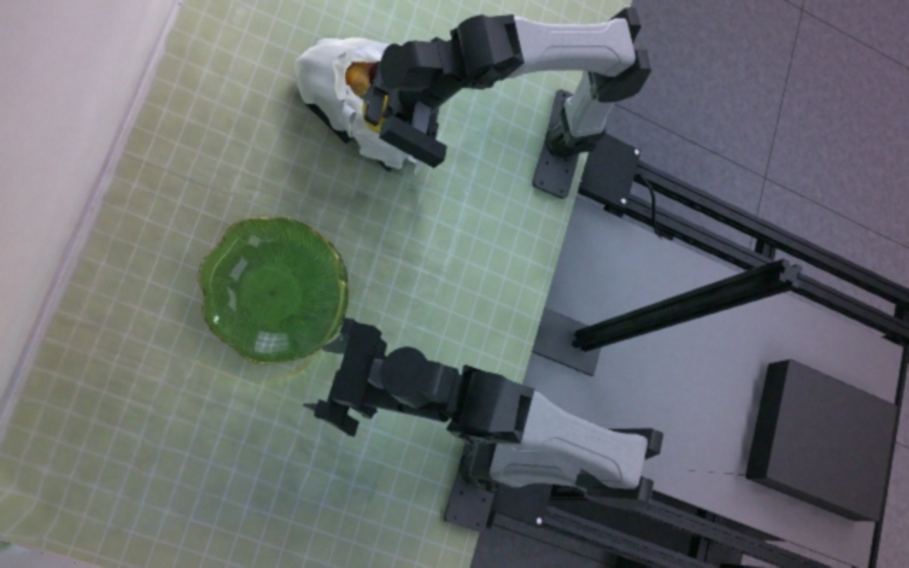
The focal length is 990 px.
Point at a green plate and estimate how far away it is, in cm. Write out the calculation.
Location: (296, 271)
Edge pixels: (217, 244), (332, 336)
Apparent size = sqrt((332 - 217)^2 + (336 - 244)^2) = 147 px
True size ≈ 22.4 cm
Depth = focal length * true size / apparent size = 990 * 22.4 / 147 = 150.9 cm
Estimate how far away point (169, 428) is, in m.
1.47
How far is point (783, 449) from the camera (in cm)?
179.8
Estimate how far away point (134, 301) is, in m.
1.48
